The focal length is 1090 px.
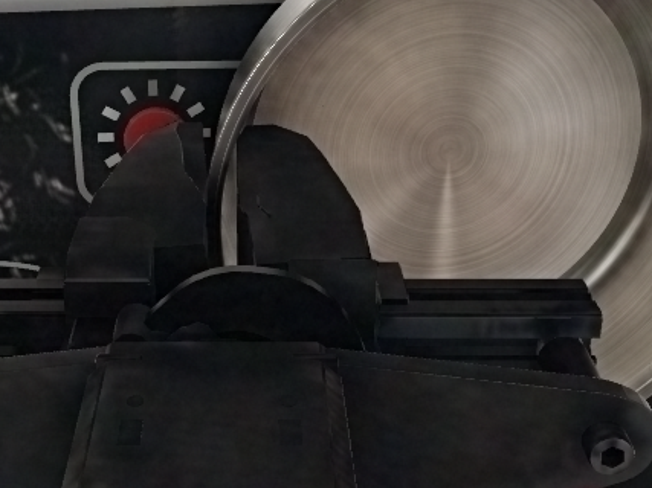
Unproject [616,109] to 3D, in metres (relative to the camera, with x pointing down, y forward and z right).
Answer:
(-0.026, 0.209, 0.055)

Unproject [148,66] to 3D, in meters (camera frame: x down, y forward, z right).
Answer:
(-0.034, 0.204, -0.034)

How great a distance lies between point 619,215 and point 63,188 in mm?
110

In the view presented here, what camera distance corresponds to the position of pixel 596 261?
224mm

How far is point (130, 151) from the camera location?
16.6 centimetres

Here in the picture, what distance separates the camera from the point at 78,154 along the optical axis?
0.209 metres

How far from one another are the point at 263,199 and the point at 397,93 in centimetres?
5.4

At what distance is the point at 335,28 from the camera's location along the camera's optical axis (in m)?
0.191

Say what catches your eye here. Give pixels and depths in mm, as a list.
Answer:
- silver pan [616,81]: 207 mm

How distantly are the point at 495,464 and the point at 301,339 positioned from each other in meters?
0.027

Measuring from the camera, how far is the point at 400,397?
128 mm

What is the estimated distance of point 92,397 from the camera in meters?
0.118

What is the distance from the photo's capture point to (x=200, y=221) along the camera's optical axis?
0.145 metres

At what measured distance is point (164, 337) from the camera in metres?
0.131
